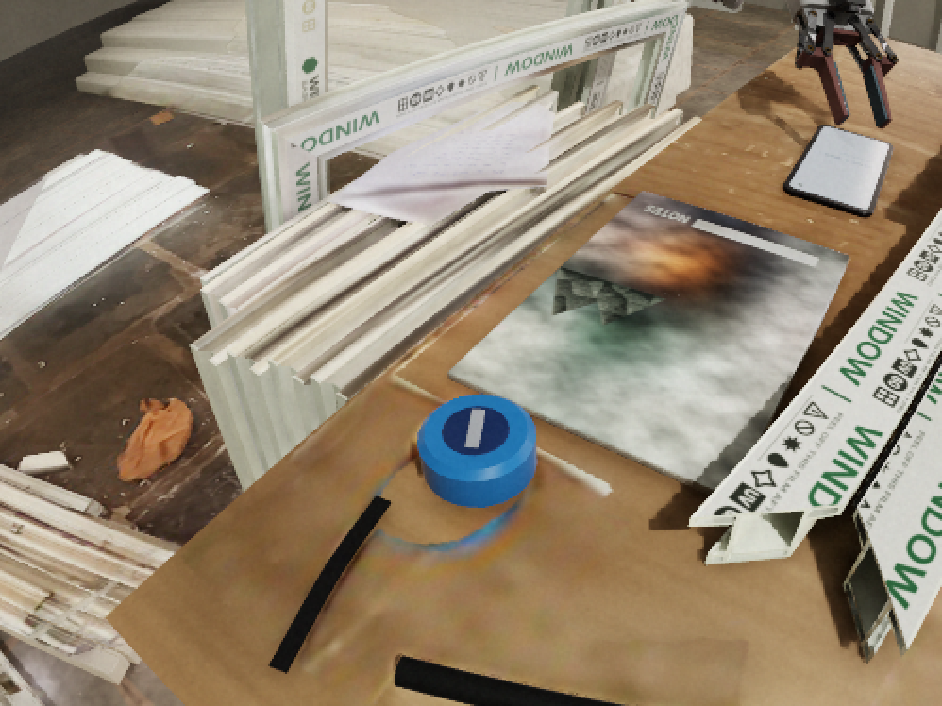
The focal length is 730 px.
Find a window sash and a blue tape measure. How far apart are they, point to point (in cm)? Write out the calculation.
Window sash: at (287, 165), depth ~ 56.6 cm
Blue tape measure: at (487, 452), depth ~ 35.0 cm
Gap in the image plane ~ 27.5 cm
Depth gap = 56.6 - 35.0 = 21.6 cm
Straight-line distance = sqrt(gap in the image plane**2 + depth gap**2) = sqrt(27.5**2 + 21.6**2) = 35.0 cm
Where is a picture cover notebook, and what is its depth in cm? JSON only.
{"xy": [639, 355], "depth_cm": 42.5}
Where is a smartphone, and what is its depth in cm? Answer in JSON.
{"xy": [822, 170], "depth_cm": 59.0}
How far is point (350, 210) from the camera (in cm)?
61.3
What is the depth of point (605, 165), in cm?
61.5
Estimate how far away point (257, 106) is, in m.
0.600
